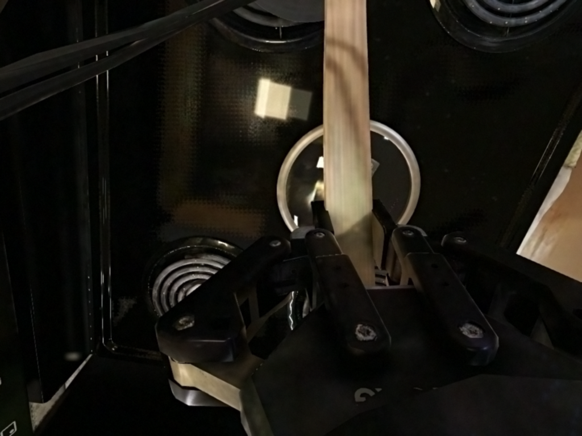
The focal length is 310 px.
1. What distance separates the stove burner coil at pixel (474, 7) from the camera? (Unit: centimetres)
That's 31.3 cm.
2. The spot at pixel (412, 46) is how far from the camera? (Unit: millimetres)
It's about 339 mm away.
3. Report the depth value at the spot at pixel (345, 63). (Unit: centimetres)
I'd say 15.3 cm.
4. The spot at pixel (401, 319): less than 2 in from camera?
no
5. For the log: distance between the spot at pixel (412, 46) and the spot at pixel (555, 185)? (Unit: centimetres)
Just about 30.6 cm.
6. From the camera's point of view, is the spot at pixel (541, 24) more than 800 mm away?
no
